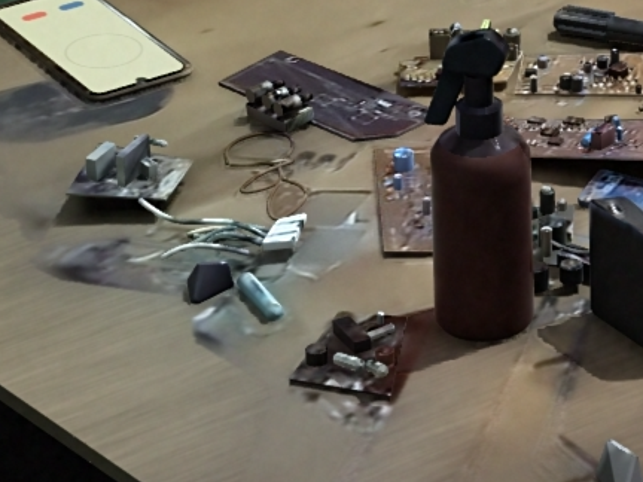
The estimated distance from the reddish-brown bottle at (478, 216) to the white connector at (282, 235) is 19 centimetres.
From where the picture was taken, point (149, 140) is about 364 centimetres away.
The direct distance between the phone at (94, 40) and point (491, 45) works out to 52 centimetres.
